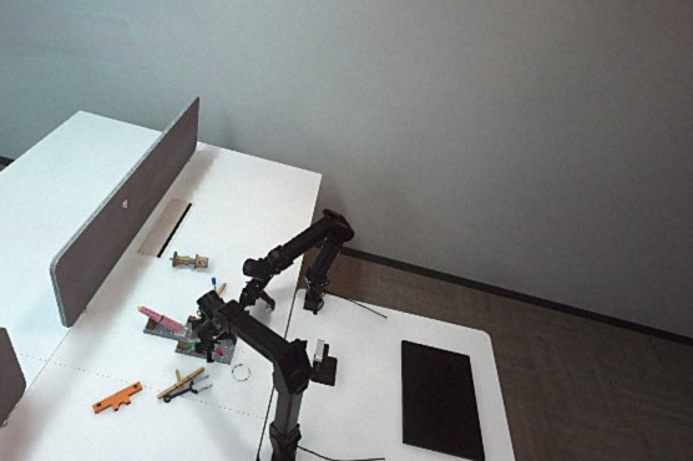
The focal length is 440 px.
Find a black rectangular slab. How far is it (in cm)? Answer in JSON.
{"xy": [429, 424], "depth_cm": 142.7}
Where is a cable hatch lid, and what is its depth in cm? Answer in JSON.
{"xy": [161, 236], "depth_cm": 187.1}
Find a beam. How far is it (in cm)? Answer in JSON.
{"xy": [115, 398], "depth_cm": 131.3}
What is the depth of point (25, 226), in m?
1.763
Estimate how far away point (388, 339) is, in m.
1.684
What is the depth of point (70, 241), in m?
1.318
